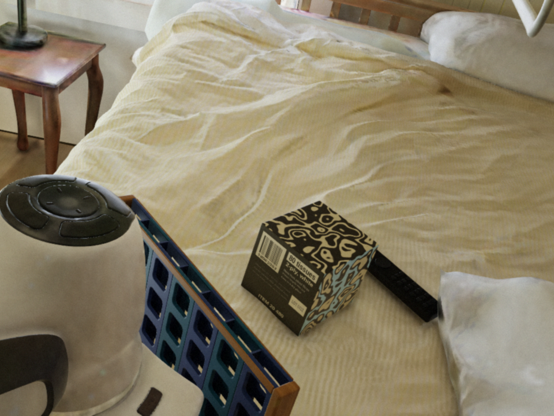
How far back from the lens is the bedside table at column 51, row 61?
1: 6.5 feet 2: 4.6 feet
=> 1
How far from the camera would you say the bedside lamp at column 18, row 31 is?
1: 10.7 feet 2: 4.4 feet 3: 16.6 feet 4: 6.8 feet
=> 4
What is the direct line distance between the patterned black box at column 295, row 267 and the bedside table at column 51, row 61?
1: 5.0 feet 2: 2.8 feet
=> 1
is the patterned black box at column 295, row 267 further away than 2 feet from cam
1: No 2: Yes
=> 2
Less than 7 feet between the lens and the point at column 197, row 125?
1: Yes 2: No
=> 1
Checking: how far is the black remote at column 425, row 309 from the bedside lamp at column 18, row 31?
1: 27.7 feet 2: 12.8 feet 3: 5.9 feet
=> 3
